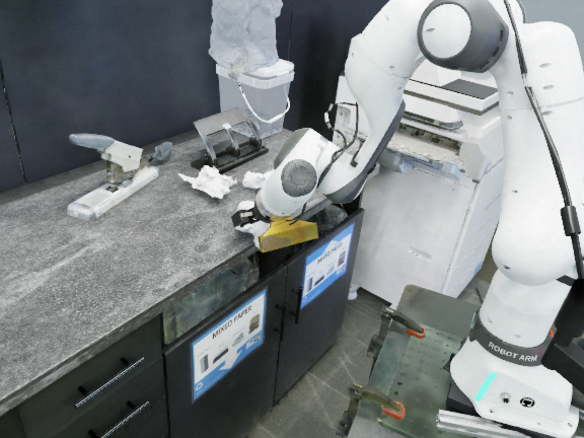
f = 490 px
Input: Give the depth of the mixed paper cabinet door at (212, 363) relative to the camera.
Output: 129 cm
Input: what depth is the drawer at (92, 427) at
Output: 101 cm
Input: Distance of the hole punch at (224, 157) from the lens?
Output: 155 cm
